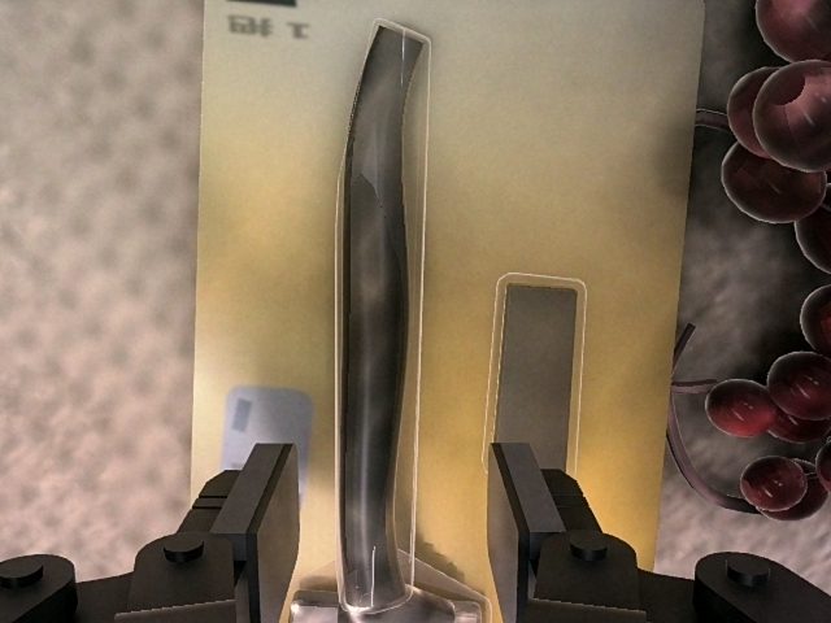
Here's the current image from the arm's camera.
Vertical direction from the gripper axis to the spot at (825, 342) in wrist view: up
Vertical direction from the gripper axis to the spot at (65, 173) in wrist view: up
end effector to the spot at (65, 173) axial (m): 0.024
